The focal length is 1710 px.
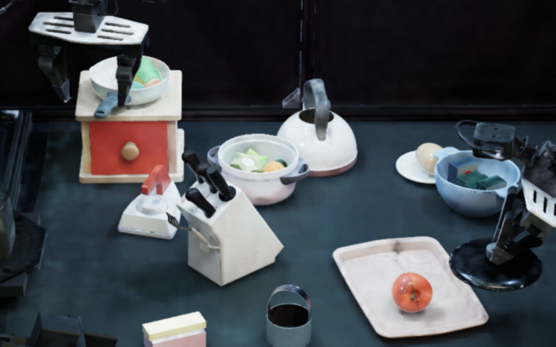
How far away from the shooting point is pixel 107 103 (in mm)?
2345

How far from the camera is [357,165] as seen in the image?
8.246 feet

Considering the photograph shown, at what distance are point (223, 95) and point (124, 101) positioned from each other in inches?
16.81

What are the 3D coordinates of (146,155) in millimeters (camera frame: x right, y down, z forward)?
(-188, -26, 2438)

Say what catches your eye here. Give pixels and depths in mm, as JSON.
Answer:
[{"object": "black-handled knife", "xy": [195, 198], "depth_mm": 2127}, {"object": "toy sharpening steel", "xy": [229, 191], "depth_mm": 2165}, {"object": "white kettle", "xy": [318, 124], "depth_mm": 2450}]

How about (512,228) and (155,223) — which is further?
(155,223)

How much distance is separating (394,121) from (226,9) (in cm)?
31.3

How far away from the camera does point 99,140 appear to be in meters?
2.422

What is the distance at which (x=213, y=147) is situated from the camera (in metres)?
2.450

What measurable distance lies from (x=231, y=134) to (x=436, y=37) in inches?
13.58

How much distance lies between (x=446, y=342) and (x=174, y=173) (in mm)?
537

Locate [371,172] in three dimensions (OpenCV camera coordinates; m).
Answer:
(0.136, -0.002, 2.495)

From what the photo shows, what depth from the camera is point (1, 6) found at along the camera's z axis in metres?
2.551

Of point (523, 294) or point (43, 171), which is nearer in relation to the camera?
point (523, 294)

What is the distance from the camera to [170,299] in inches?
86.29

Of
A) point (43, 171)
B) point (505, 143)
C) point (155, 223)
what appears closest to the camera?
point (505, 143)

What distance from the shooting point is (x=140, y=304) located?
2180mm

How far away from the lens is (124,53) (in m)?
2.172
